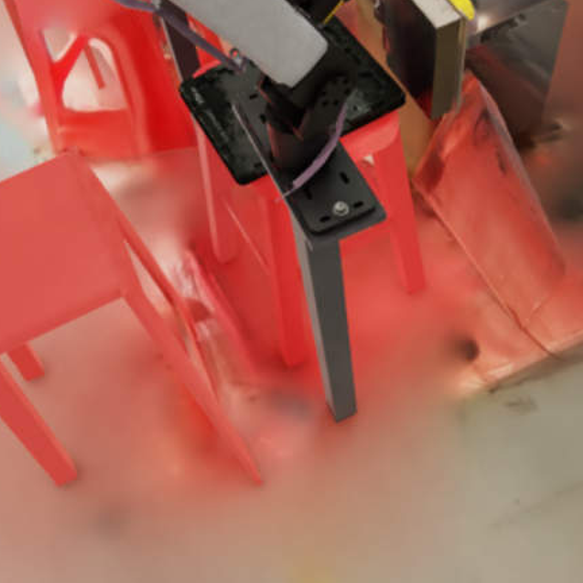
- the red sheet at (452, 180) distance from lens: 147.0 cm.
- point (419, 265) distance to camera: 149.0 cm.
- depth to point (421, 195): 166.5 cm.
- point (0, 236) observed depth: 108.7 cm.
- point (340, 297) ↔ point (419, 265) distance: 48.2 cm.
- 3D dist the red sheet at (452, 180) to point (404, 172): 25.3 cm.
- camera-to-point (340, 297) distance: 104.5 cm.
